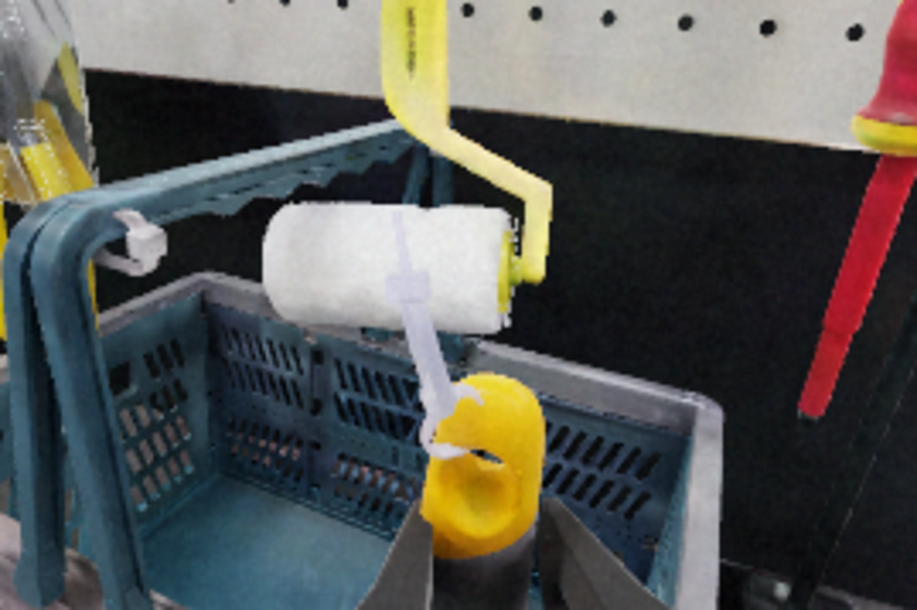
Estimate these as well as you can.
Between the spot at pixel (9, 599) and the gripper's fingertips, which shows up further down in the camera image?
The spot at pixel (9, 599)

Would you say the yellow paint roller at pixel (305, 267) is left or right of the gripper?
Left

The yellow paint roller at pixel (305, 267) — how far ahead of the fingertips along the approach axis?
9.2 centimetres

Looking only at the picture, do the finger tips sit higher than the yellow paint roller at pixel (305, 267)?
No

